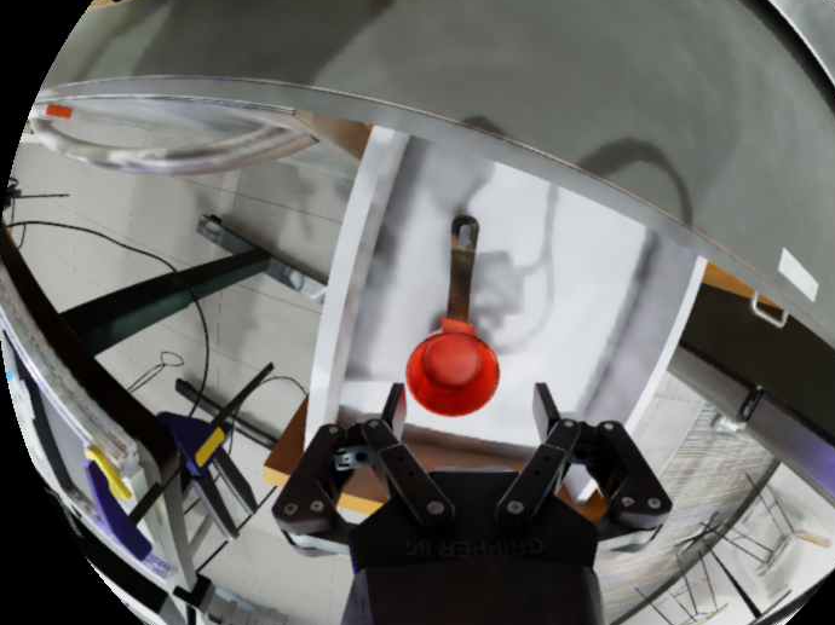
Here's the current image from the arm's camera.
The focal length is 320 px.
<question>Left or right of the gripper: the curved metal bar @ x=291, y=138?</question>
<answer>left</answer>
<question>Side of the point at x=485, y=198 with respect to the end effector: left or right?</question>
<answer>right</answer>
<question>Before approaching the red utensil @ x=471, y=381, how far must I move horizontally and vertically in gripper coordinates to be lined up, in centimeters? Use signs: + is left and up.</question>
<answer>[-0.2, -2.4]</answer>
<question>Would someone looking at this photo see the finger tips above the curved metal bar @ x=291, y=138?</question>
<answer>no</answer>
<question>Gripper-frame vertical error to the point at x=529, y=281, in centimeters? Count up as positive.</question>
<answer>+5.1</answer>
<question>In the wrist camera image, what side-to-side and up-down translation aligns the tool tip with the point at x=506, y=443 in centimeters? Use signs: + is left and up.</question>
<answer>[-3.5, -10.0]</answer>
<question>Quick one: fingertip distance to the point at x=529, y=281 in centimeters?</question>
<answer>9.5</answer>
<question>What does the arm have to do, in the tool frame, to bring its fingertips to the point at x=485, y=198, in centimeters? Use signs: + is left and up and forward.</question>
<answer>[-1.2, +11.2, +6.5]</answer>
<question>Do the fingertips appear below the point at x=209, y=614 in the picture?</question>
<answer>no</answer>
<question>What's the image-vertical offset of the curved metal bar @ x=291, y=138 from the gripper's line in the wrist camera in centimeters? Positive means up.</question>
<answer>+15.6</answer>
